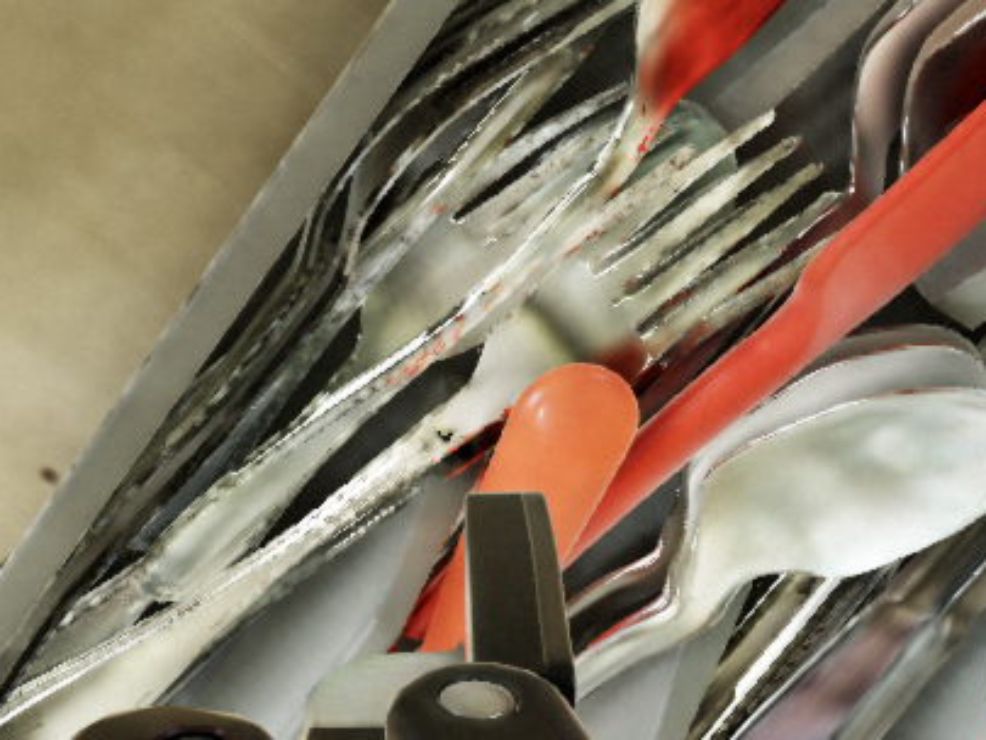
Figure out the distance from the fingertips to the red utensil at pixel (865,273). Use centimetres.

14.9 centimetres

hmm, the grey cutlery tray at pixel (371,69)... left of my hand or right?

Left

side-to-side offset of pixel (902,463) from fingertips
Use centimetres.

Right 5.6 centimetres

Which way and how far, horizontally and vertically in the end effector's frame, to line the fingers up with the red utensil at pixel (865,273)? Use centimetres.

Right 4.3 centimetres; down 1.0 centimetres

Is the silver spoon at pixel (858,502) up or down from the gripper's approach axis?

Down

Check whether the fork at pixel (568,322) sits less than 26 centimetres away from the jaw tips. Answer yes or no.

Yes

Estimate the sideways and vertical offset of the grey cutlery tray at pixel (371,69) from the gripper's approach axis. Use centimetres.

Left 3.8 centimetres; up 2.7 centimetres

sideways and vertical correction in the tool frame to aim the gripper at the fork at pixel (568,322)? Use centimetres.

Left 0.4 centimetres; down 2.5 centimetres

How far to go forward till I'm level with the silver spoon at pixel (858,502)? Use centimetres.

16.7 centimetres

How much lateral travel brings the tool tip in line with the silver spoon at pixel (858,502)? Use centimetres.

Right 5.0 centimetres

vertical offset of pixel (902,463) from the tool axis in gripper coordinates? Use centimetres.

Down 5.1 centimetres

